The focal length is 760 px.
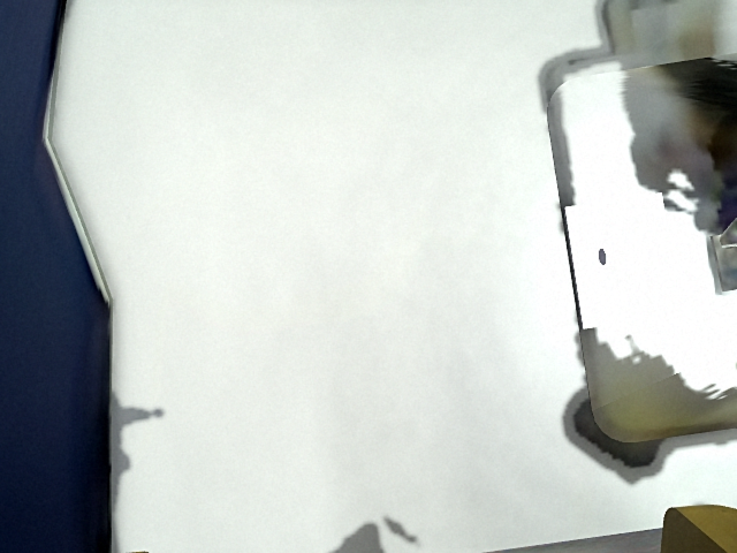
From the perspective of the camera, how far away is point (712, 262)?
1.218 ft

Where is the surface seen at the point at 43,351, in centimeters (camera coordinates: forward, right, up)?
(37.4, -15.9, -3.7)

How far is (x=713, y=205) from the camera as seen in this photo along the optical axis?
37.2 centimetres

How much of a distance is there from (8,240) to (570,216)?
0.275m

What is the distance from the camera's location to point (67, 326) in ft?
1.227

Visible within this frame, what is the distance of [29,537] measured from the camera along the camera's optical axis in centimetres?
37.3

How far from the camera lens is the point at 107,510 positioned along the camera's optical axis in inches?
14.68

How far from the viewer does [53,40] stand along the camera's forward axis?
376 millimetres

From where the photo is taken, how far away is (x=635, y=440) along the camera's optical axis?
1.218 ft

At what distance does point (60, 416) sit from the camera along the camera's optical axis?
14.70 inches

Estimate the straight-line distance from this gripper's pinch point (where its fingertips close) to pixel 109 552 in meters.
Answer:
0.330

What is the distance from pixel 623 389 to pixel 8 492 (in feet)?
0.997

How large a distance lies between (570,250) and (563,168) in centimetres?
4.0

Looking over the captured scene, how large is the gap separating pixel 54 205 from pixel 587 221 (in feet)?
0.855

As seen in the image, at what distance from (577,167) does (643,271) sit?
0.060 meters

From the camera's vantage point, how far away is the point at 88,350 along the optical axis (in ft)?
1.225

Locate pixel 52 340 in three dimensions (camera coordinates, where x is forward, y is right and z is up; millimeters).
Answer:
(374, -155, -31)

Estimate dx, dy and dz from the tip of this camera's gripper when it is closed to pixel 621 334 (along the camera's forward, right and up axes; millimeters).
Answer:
(282, 118, 6)

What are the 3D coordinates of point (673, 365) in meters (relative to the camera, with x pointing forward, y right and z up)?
(0.371, 0.148, -0.043)

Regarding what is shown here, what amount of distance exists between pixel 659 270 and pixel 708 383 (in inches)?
2.35

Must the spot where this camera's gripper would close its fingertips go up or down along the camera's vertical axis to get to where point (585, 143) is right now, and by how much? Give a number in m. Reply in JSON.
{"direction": "up", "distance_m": 0.099}

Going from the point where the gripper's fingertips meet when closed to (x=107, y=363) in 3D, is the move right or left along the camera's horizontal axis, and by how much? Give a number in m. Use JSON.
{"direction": "left", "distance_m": 0.132}
